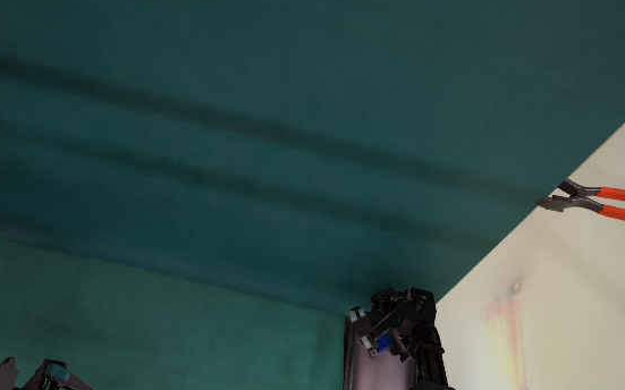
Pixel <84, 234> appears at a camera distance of one hundred thirty-three centimetres.
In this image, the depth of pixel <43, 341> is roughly one hundred twenty-five centimetres.
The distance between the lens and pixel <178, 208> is one hundred twenty centimetres.
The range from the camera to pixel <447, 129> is ninety-one centimetres.
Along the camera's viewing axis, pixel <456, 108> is eighty-seven centimetres out.
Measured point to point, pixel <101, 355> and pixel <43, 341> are twelve centimetres apart.
